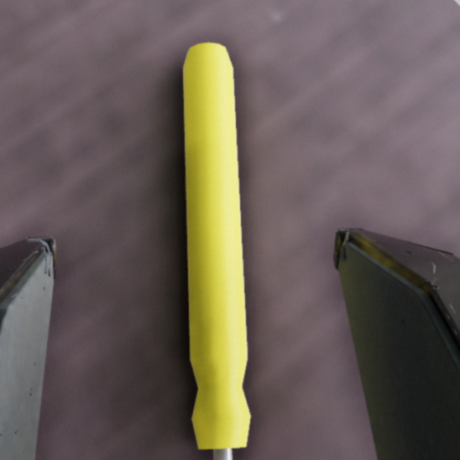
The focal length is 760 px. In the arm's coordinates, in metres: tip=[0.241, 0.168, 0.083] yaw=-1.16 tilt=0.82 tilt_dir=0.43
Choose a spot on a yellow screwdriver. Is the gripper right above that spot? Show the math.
Yellow screwdriver: at (211, 200)
Where the gripper would land: (195, 266)
Offset right in the image ≈ 0.003 m
Offset up in the image ≈ 0.010 m
Image right, in the arm's axes = (cos(yaw), sin(yaw)) = (cos(-1.16), sin(-1.16)) = (0.399, -0.917)
Image up, in the arm's axes = (-sin(yaw), cos(yaw)) = (0.917, 0.399)
Move = offset right × image right + offset up × image up = 0.003 × (0.399, -0.917) + 0.010 × (0.917, 0.399) = (0.010, 0.001) m
Target = tip + move = (0.241, 0.168) + (0.010, 0.001) = (0.251, 0.169) m
Distance to move = √(0.010² + 0.001²) = 0.010 m
Lined up (within 0.02 m)? 0.010 < 0.02, so yes
